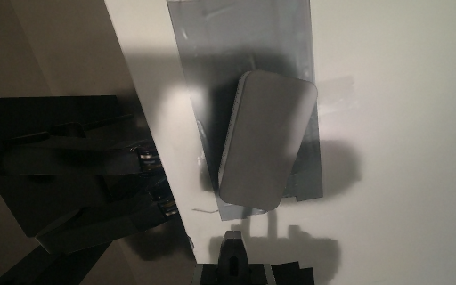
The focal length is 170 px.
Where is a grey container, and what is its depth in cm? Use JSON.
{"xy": [274, 102], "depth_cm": 18.0}
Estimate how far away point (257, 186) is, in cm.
20.9
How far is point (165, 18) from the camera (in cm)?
20.8
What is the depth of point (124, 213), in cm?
56.6
